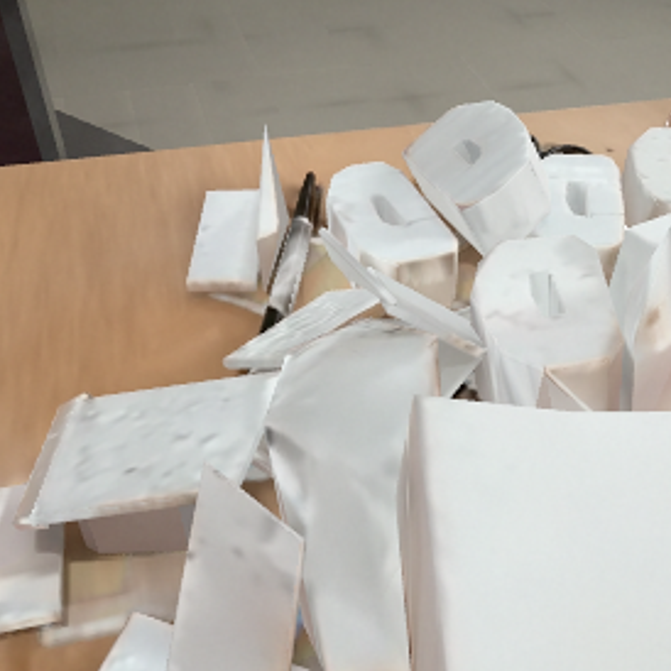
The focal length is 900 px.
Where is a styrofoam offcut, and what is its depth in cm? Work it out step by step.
Position in the image: (251, 664)
Edges: (179, 593), (295, 614)
Span in pixels = √((295 - 179)² + (614 - 593)²) = 118 px
Real span ≈ 2.8 cm
Distance from the camera = focal length · real span / span in pixels = 900 · 2.8 / 118 = 21.4 cm
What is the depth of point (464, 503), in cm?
15.5
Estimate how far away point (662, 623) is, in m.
0.144
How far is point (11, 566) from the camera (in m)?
0.236
